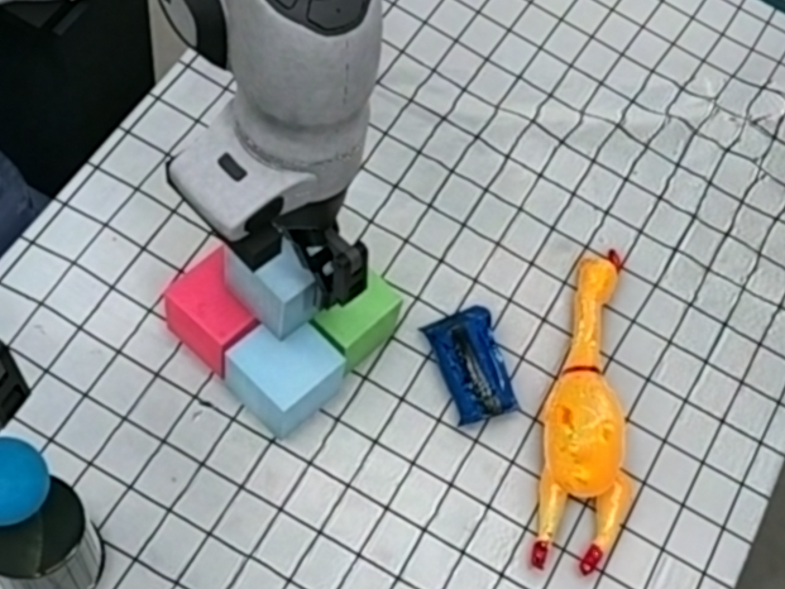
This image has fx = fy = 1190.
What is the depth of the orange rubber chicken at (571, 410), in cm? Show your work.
Actual size ≈ 7.0 cm
Edges: (543, 408), (623, 414)
Apparent size = √((623 − 543)² + (414 − 408)²) = 80 px
Depth = focal length × actual size / apparent size = 1190 × 7.0 / 80 = 104.1 cm
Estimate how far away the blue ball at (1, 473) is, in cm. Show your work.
Actual size ≈ 6.2 cm
Edges: (1, 436), (1, 525)
Apparent size = 525 − 436 = 89 px
Depth = focal length × actual size / apparent size = 1190 × 6.2 / 89 = 82.9 cm
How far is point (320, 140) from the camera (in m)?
0.741
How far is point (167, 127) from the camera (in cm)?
113.1
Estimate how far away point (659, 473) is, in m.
1.083
